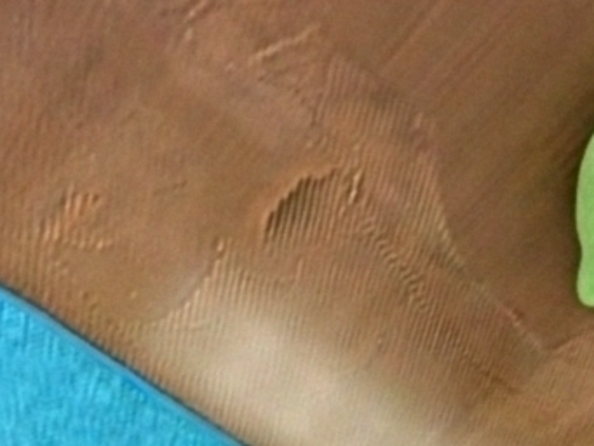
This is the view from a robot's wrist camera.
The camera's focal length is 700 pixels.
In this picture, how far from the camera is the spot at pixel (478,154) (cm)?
approx. 15.2 cm

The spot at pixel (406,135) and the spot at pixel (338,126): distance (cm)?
approx. 1.5 cm

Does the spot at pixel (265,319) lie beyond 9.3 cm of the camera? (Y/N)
Y

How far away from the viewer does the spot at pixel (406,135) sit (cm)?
approx. 15.1 cm

